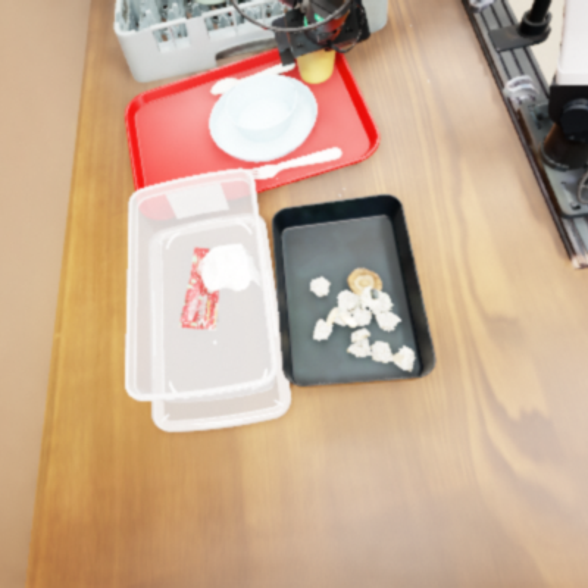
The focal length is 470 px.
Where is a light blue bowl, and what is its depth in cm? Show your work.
Location: (266, 102)
Edges: (226, 108), (295, 108)
Size in the image = 295 - 226 = 69 px
Real size: about 11.7 cm
Depth = focal length * real size / size in the image = 470 * 11.7 / 69 = 79.7 cm
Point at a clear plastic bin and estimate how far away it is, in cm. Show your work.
Location: (208, 375)
Edges: (126, 296), (267, 279)
Size in the image = sqrt((267 - 126)^2 + (296 - 279)^2) = 142 px
Real size: about 18.7 cm
Depth = focal length * real size / size in the image = 470 * 18.7 / 142 = 61.9 cm
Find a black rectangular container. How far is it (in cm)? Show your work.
Location: (365, 241)
Edges: (344, 198), (361, 383)
Size in the image = sqrt((361 - 344)^2 + (383 - 198)^2) = 186 px
Real size: about 26.7 cm
Depth = focal length * real size / size in the image = 470 * 26.7 / 186 = 67.5 cm
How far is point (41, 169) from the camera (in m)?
0.785
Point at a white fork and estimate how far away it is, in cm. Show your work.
Location: (322, 156)
Edges: (258, 173), (340, 152)
Size in the image = sqrt((340 - 258)^2 + (173 - 152)^2) = 85 px
Real size: about 13.6 cm
Depth = focal length * real size / size in the image = 470 * 13.6 / 85 = 75.2 cm
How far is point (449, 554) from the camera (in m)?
0.529
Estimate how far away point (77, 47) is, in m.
0.988
